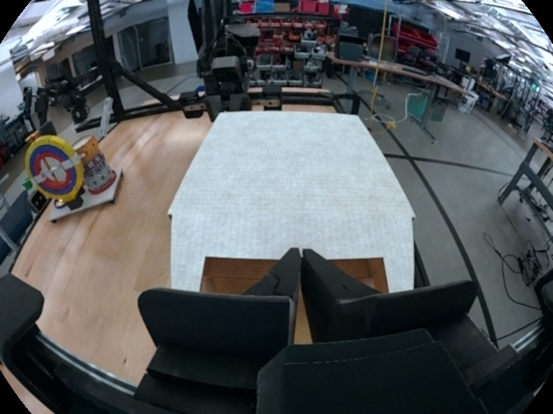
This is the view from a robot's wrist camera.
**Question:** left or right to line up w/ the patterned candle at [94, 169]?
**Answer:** It's left for the patterned candle at [94, 169].

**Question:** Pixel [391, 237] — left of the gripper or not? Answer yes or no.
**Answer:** No.

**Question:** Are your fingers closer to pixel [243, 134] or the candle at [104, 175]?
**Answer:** That would be pixel [243, 134].

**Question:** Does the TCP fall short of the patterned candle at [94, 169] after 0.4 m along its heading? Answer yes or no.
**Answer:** No.

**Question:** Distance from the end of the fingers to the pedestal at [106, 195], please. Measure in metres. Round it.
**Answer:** Around 0.39 m to the pedestal at [106, 195].

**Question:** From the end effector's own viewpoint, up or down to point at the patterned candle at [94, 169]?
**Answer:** Should be up.

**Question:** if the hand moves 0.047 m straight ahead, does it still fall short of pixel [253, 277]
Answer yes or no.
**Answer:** Yes.

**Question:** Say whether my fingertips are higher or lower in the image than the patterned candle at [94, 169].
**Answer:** In the image, the fingertips appear lower than the patterned candle at [94, 169].

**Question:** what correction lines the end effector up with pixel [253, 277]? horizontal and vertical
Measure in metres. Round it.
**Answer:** 0.04 m left and 0.09 m down, roughly.

